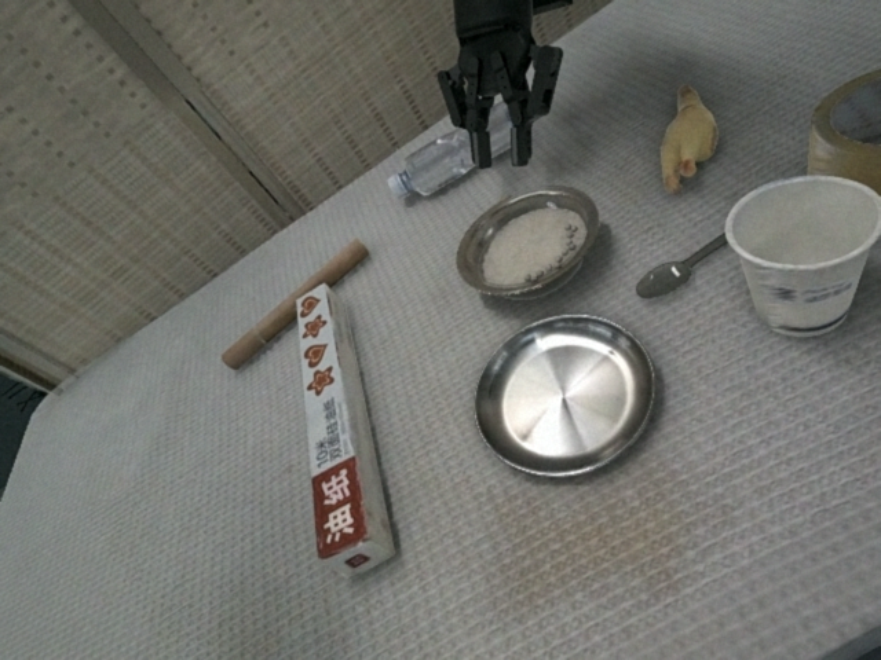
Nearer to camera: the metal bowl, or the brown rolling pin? The metal bowl.
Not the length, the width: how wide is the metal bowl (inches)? About 5.4 in.
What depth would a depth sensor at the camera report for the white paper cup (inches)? About 13.2 in.
